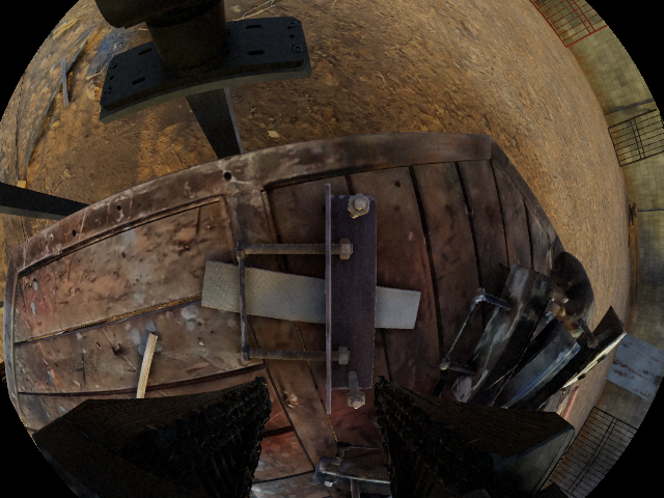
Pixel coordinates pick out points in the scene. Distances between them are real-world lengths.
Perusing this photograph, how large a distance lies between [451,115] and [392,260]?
4.136 feet

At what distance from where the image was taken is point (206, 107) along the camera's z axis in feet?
0.718

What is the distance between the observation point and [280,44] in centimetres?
16.3

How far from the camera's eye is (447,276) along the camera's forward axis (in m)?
0.234

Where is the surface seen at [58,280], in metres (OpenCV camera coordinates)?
(-0.265, 0.031, 0.128)

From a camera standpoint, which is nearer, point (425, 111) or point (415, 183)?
point (415, 183)

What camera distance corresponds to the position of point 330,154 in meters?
0.198

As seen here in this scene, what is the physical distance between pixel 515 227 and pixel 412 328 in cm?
21.0

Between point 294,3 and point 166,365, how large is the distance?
1.558 m

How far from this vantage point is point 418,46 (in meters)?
1.020

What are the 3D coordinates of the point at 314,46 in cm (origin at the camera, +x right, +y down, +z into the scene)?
(-8.0, -95.1, 87.0)

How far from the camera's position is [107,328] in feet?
0.481

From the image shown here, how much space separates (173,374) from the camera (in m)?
0.165

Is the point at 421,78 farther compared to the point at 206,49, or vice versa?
the point at 421,78

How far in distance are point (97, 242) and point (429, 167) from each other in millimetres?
330

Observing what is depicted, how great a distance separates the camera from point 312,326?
0.651 feet

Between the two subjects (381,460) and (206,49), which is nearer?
(206,49)
